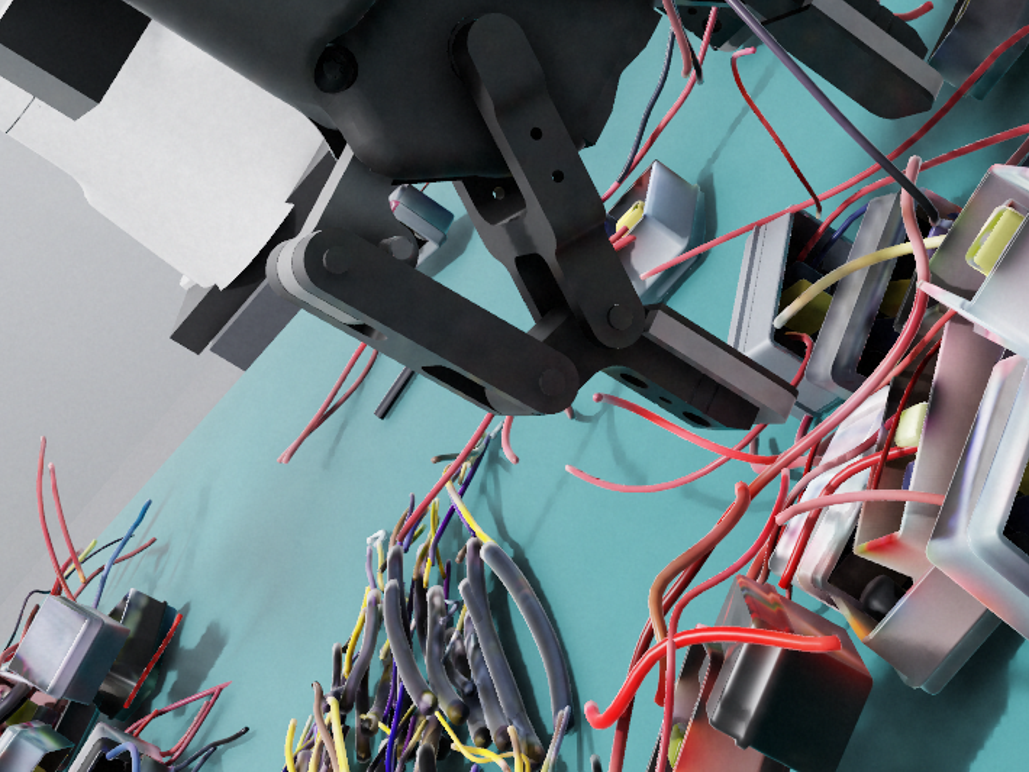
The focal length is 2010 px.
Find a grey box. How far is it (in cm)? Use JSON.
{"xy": [71, 633], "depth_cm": 73.4}
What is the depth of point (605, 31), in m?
0.393
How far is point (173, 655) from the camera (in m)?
0.817
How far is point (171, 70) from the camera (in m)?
1.059
